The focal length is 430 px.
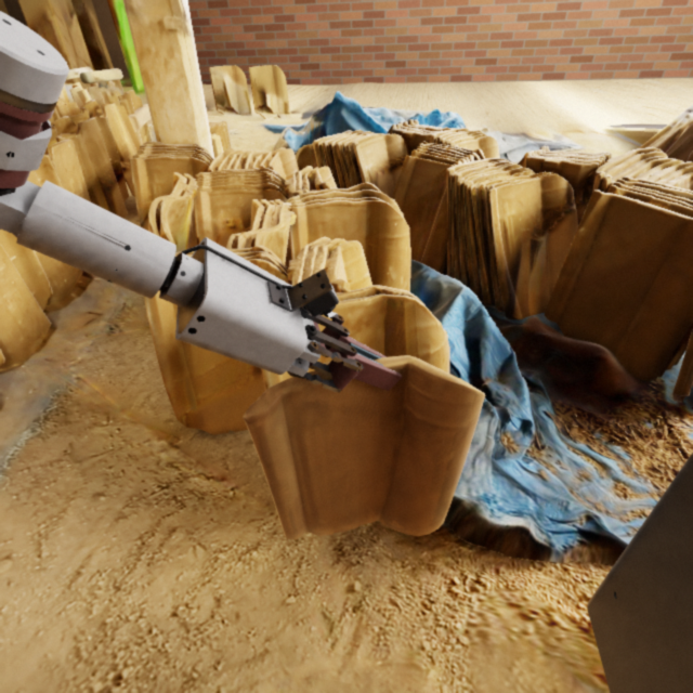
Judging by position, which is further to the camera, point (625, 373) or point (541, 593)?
point (625, 373)

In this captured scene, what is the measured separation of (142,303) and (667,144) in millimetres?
1791

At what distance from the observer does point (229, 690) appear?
0.484 meters

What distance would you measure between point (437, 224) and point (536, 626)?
88.1 centimetres

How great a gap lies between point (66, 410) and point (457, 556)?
2.496 feet

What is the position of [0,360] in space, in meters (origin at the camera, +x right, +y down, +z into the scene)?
(-0.693, 0.027, 0.864)

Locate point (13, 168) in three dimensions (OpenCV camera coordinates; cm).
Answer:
(-16.7, -8.9, 21.6)

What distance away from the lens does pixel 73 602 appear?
562mm

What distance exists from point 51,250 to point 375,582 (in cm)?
53.2

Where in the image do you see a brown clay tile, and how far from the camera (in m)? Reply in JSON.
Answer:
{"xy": [423, 427], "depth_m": 0.443}

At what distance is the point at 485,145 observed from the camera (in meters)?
1.307

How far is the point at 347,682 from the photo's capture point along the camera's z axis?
0.485m

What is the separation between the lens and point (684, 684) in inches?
9.13

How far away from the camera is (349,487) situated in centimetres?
52.8

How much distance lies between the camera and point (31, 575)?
0.596 meters

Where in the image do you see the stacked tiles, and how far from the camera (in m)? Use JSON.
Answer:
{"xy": [496, 284], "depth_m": 0.973}

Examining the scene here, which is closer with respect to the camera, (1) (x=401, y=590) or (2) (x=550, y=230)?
(1) (x=401, y=590)

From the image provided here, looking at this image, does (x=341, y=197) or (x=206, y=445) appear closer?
(x=206, y=445)

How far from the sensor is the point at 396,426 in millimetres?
470
